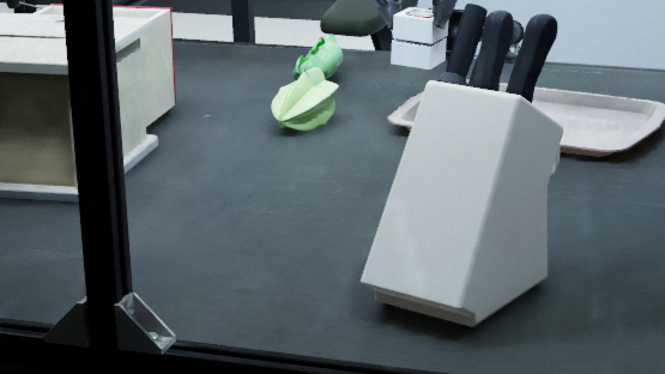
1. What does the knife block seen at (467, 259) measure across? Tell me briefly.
It measures about 106 millimeters.
